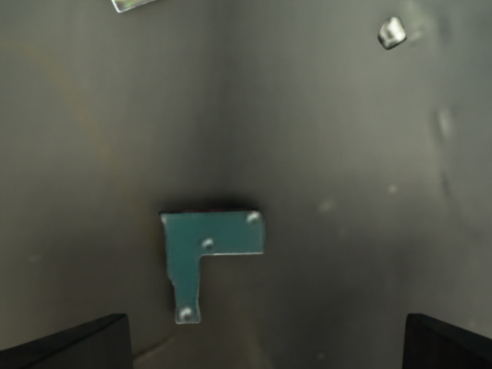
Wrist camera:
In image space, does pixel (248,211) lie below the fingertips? No.
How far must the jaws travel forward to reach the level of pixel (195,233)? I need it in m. About 0.041 meters along the axis.
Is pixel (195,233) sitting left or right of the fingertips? The answer is left.
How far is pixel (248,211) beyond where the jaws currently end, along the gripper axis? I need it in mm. 41 millimeters ahead.
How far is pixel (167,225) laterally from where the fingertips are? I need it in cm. 2.4 centimeters to the left, roughly.
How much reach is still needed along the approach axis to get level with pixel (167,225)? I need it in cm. 4.1 centimeters in the pointing direction.
